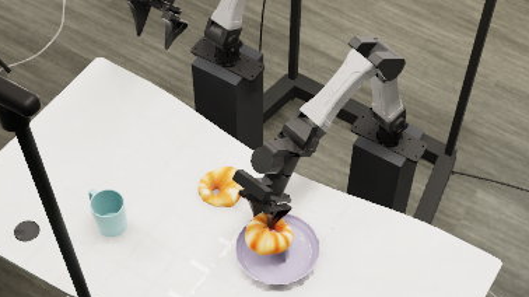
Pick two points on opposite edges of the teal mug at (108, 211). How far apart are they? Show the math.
True size ≈ 11.5 cm
Edge pixels: (105, 189), (112, 237)
Size in pixels = √((112 - 105)² + (237 - 189)²) = 49 px
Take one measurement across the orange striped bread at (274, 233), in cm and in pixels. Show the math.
True size ≈ 11.1 cm
Edge pixels: (244, 233), (293, 233)
Size in pixels = 293 - 244 = 49 px
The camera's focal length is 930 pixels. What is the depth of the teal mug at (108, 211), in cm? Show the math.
Depth = focal length × true size / size in pixels = 930 × 11.5 / 49 = 218.3 cm
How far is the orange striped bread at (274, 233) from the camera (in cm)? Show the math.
Depth = focal length × true size / size in pixels = 930 × 11.1 / 49 = 210.7 cm
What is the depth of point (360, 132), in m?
2.450
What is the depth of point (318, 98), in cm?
204.0
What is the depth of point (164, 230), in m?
2.214
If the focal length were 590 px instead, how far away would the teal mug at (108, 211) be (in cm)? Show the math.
Depth = focal length × true size / size in pixels = 590 × 11.5 / 49 = 138.5 cm
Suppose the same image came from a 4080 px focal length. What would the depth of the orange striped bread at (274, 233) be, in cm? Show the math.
Depth = focal length × true size / size in pixels = 4080 × 11.1 / 49 = 924.2 cm
